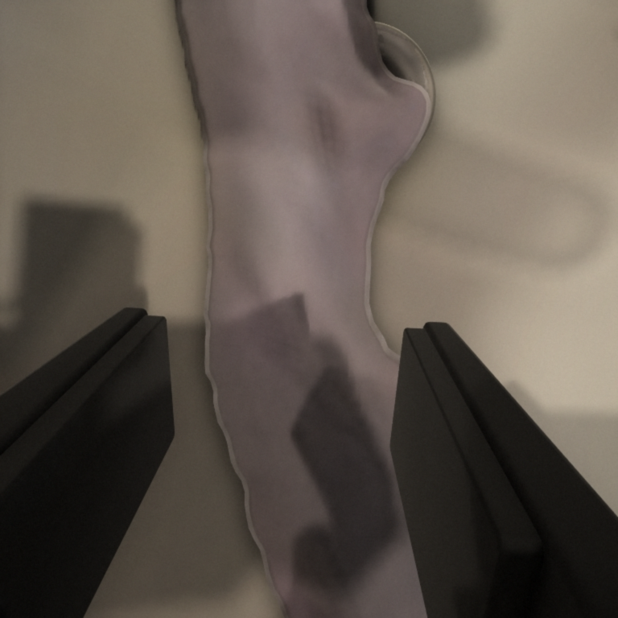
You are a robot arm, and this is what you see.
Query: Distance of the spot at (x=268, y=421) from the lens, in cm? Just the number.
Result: 12.6
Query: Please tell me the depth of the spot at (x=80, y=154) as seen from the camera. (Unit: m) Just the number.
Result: 0.140
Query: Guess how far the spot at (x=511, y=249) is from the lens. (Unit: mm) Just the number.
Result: 158
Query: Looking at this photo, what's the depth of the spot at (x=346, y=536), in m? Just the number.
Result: 0.113
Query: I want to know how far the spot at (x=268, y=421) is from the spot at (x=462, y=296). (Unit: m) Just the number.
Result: 0.082
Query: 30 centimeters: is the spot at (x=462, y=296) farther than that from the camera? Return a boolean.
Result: false
